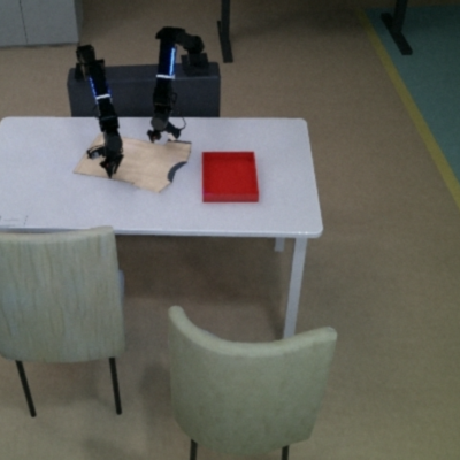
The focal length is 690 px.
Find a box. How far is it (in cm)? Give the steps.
Pixel: (217, 168)
Opposite edges: (202, 177), (257, 177)
Apparent size = 257 - 202 = 55 px
Physical size ≈ 22.2 cm
Distance from the camera = focal length * physical size / apparent size = 690 * 22.2 / 55 = 278.5 cm
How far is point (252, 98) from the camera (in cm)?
466.3
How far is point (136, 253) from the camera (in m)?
3.566
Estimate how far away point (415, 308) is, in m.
3.199
